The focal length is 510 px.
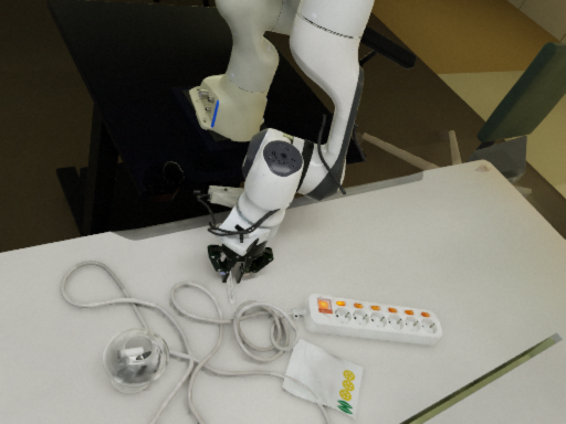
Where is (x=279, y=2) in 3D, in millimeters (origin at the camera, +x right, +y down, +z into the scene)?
(-8, -433, 1063)

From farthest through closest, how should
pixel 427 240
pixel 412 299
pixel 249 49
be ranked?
pixel 427 240
pixel 412 299
pixel 249 49

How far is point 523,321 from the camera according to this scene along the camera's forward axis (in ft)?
4.247

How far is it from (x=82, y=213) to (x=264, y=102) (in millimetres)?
916

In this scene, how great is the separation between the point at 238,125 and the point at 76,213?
2.866 ft

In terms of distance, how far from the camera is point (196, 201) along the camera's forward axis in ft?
6.366

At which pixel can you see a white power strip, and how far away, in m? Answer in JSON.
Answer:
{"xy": [348, 320], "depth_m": 1.085}

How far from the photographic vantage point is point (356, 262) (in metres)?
1.244

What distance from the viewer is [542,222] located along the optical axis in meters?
1.633

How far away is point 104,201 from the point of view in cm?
161.7

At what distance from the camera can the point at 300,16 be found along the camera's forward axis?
0.787m

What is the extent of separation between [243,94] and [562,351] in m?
1.001

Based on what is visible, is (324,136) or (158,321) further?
(324,136)

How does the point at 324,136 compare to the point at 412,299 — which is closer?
the point at 412,299

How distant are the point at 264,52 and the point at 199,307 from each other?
576mm

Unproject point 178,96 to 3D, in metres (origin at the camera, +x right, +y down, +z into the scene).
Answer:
(-0.272, -0.301, 1.337)

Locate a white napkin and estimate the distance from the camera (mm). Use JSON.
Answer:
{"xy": [318, 373], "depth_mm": 998}

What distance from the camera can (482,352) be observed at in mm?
1180

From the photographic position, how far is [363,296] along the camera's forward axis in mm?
1177

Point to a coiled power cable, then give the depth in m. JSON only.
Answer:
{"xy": [158, 414], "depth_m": 0.815}
